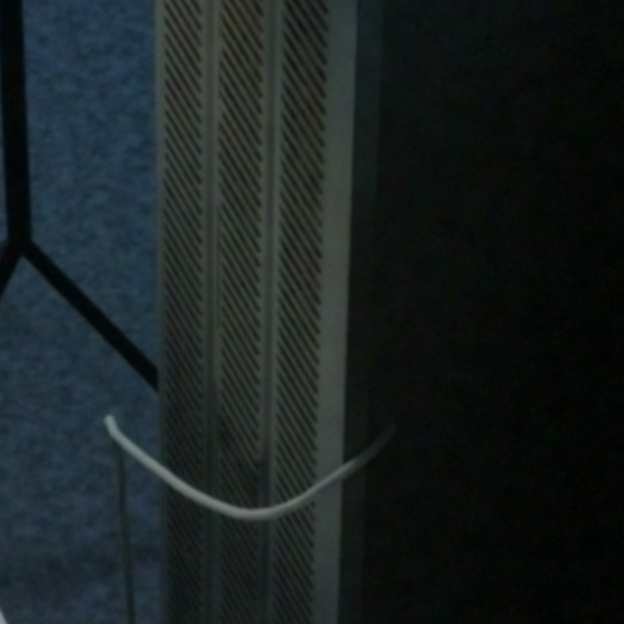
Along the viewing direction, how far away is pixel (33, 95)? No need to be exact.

about 19 ft

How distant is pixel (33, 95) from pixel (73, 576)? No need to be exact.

about 2 ft

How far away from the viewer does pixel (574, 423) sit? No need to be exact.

about 14 ft

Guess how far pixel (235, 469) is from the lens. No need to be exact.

about 15 ft

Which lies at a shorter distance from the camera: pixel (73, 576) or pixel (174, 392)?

pixel (174, 392)

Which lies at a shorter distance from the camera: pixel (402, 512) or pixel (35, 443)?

pixel (402, 512)

